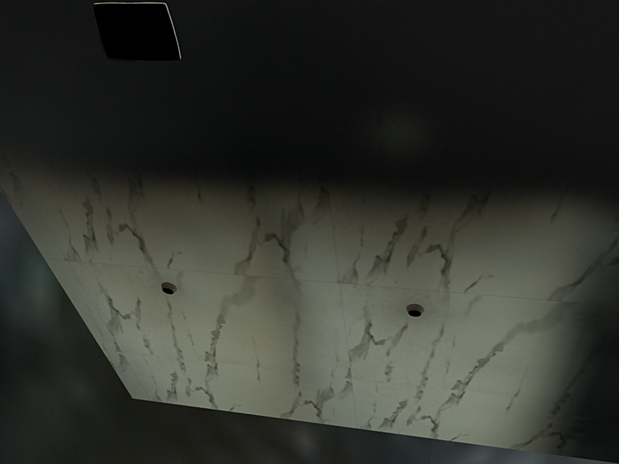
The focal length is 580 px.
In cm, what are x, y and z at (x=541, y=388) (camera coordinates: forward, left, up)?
(129.2, -52.1, -35.3)

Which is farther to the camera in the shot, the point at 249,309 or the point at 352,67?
the point at 249,309

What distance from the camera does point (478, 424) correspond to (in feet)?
4.773

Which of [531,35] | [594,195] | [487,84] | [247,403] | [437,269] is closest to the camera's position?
[531,35]

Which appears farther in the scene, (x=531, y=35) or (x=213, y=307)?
(x=213, y=307)

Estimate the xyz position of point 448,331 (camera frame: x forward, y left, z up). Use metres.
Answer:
(1.216, -0.293, -0.210)

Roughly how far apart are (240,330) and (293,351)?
0.138 m

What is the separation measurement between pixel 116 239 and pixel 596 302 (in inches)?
37.73

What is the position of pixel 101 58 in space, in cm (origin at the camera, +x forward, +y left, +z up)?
(91.5, 32.5, 27.2)

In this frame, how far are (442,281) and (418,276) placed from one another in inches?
1.85

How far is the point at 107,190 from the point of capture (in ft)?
3.700

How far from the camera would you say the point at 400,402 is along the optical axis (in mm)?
1460

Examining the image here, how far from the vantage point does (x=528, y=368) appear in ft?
4.094

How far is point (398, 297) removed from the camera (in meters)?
1.173

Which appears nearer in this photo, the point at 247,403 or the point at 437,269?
the point at 437,269

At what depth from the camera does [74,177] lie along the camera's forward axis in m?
1.122

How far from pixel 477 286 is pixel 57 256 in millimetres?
914

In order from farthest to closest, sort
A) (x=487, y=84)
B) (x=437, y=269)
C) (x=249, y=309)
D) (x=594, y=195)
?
(x=249, y=309)
(x=437, y=269)
(x=594, y=195)
(x=487, y=84)

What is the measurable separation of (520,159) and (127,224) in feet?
2.503

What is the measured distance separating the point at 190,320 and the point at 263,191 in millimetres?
491

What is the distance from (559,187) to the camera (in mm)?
904

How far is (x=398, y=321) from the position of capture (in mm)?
1227

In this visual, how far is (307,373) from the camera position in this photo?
1.452 m
